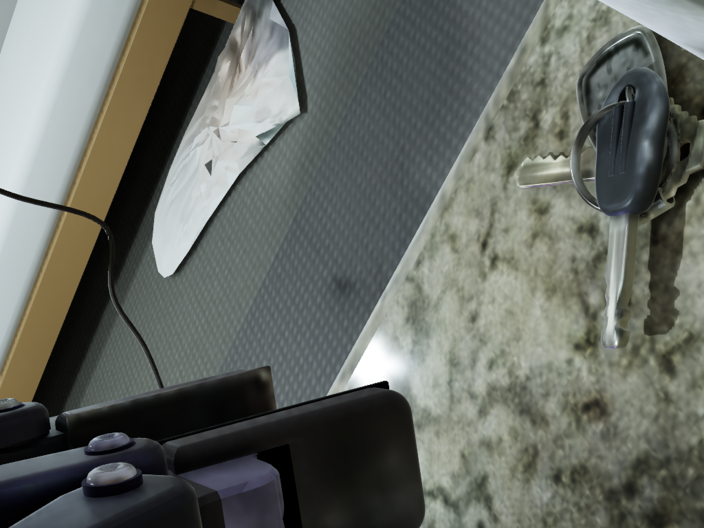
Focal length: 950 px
**Question:** How far does the keys at (620, 102) lie from the point of view of this shot?
**Answer:** 9 inches

**Question:** How far does point (473, 259) lie from the point of view of this shot?
**Answer:** 10 inches

**Question:** How far does point (641, 524) lie from the point of view of this shot?
**Answer:** 8 inches

**Question:** How far does point (672, 104) lie from the point of view of this shot?
**Answer:** 8 inches

